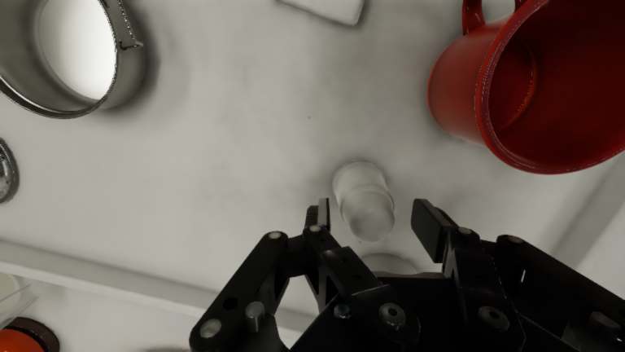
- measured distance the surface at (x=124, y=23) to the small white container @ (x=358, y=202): 7.8 inches.
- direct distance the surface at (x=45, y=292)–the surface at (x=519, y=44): 20.1 inches.
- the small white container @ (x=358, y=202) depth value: 6.2 inches.
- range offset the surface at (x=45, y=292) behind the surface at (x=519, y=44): 3.9 inches.
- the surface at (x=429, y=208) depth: 5.7 inches.
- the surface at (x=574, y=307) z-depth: 3.3 inches.
